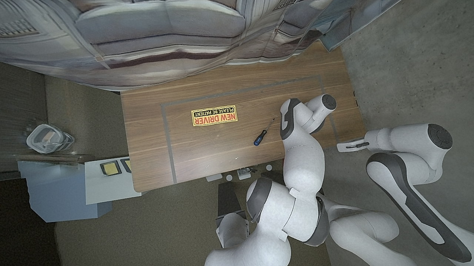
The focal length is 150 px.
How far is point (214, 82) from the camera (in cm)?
95.8
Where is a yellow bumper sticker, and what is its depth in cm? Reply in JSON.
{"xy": [217, 113], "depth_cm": 93.0}
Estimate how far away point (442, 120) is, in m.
0.697
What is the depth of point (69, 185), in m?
1.386
